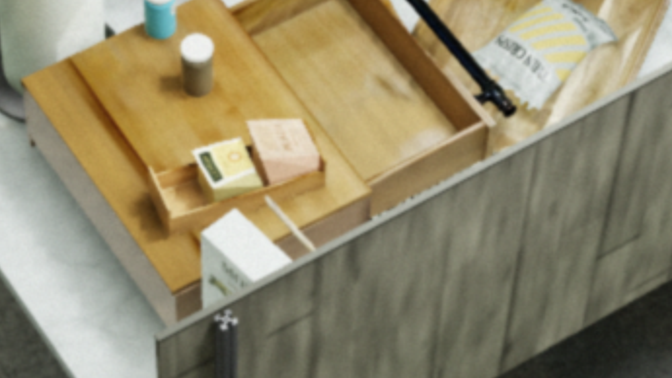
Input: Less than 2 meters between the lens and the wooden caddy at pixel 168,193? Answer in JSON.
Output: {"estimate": false}
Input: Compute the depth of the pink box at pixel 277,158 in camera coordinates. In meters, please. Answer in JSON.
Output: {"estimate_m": 3.20}
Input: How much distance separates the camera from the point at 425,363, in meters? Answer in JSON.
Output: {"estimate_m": 3.18}
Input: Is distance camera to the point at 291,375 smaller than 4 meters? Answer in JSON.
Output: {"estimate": true}
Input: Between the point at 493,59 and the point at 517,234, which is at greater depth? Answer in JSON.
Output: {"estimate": "point at 493,59"}
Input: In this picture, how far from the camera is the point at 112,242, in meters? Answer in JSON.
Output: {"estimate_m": 3.32}
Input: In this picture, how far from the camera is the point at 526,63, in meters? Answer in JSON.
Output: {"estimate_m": 3.54}
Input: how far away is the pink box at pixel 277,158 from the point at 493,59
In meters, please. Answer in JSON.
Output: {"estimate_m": 0.48}
